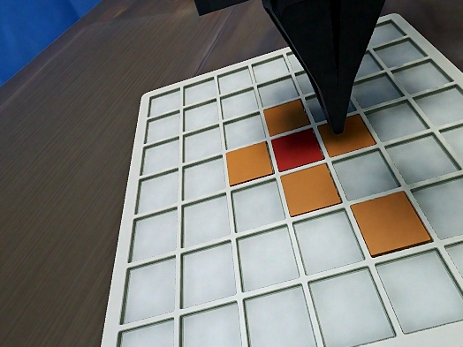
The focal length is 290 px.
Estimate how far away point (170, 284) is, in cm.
14.0
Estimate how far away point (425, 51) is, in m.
0.193
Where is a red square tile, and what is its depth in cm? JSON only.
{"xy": [307, 149], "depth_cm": 16.6}
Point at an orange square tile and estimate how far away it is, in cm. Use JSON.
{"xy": [286, 115], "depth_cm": 18.7}
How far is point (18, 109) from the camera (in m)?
0.296
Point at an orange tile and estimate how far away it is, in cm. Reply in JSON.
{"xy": [310, 192], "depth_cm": 14.9}
